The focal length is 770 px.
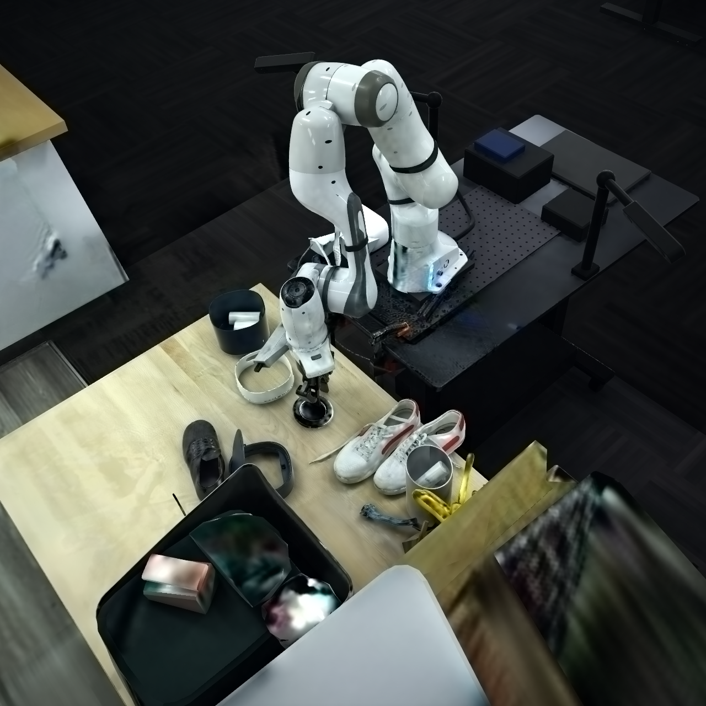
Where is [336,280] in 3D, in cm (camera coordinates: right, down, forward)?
(-3.4, -14.8, 158.4)

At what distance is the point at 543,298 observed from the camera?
6.590 feet

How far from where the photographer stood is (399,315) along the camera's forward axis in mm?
1986

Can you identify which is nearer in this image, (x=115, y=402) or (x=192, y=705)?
(x=192, y=705)

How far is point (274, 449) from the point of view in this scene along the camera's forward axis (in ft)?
5.607

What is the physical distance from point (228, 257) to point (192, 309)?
33.9 cm

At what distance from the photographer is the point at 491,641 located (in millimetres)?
1090

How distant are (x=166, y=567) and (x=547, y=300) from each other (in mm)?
1220

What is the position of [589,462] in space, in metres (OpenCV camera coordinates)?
(0.808, 0.374, 2.646)

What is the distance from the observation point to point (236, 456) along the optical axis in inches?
63.51

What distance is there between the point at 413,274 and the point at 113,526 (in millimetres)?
920

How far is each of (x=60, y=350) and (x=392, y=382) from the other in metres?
1.358

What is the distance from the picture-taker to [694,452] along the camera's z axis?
2.647 m

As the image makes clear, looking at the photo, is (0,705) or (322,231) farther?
(322,231)

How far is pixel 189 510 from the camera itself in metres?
1.635

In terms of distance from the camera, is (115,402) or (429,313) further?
(429,313)

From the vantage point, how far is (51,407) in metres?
2.947
